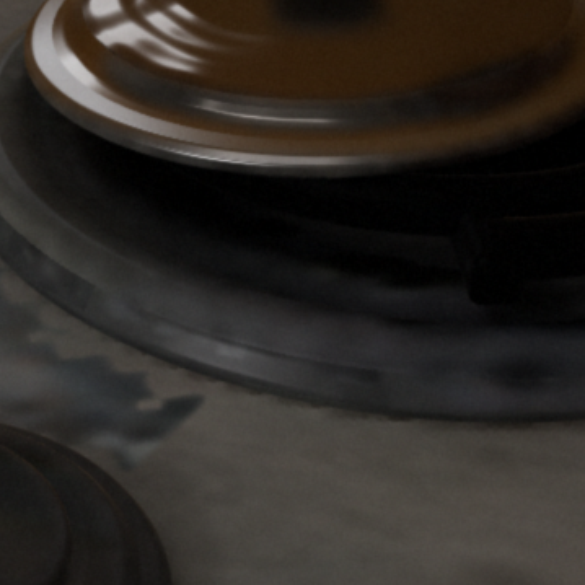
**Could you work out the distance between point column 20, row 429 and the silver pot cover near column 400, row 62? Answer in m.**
0.07 m.

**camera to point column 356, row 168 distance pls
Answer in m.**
0.18 m.

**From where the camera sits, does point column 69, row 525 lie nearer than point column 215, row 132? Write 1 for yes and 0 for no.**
1

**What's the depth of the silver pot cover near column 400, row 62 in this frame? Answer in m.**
0.19 m.

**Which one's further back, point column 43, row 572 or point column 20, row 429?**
Point column 20, row 429.

